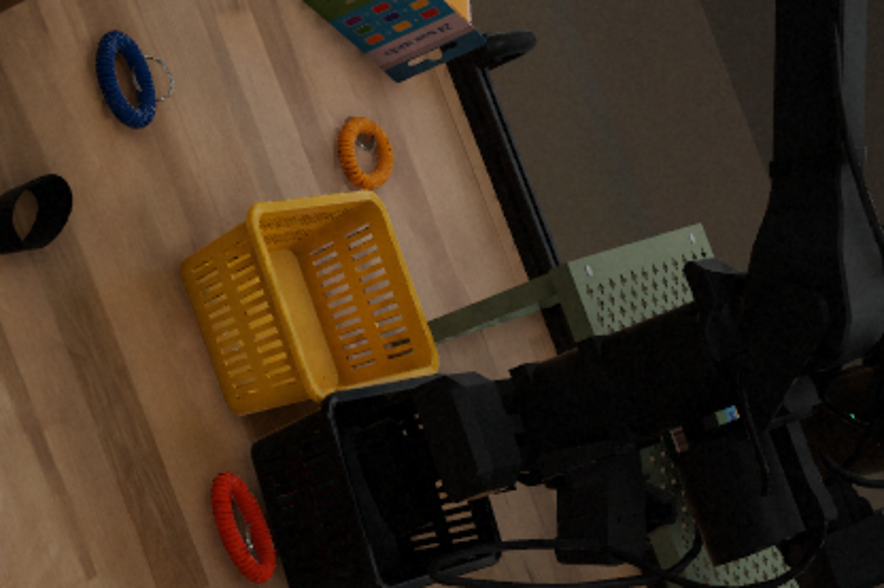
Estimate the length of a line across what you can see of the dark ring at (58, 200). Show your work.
Actual size ≈ 3.4 cm
Opposite edges: (16, 187), (42, 248)
Size in the image = √((42 - 16)² + (248 - 187)²) = 66 px
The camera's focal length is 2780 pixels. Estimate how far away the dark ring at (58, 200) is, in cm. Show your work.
Depth = focal length · actual size / size in the image = 2780 · 3.4 / 66 = 143.2 cm
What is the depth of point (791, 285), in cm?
134.1
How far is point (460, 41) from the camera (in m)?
1.776
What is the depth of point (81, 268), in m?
1.437
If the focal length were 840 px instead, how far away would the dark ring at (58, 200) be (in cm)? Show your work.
Depth = focal length · actual size / size in the image = 840 · 3.4 / 66 = 43.3 cm
